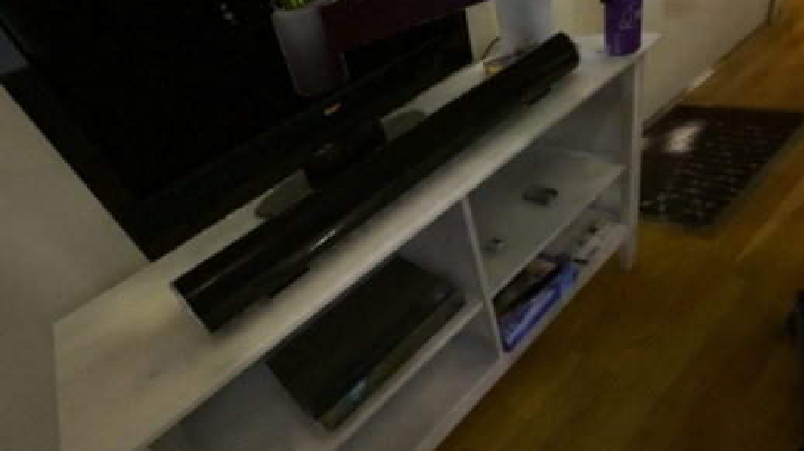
(1) how far apart the purple soda can located at <620, 11> and the black media box located at <366, 332>
Solution: Around 77.0 cm
(2) Estimate the physical length of the black media box located at <366, 332> from the picture.
Solution: Around 35.3 cm
(3) Could you check which is nearer to the camera, the purple soda can located at <620, 11> or the black soundbar located at <330, 211>?
Solution: The black soundbar
(4) Estimate depth: the black media box located at <366, 332>.
Solution: Around 79.3 cm
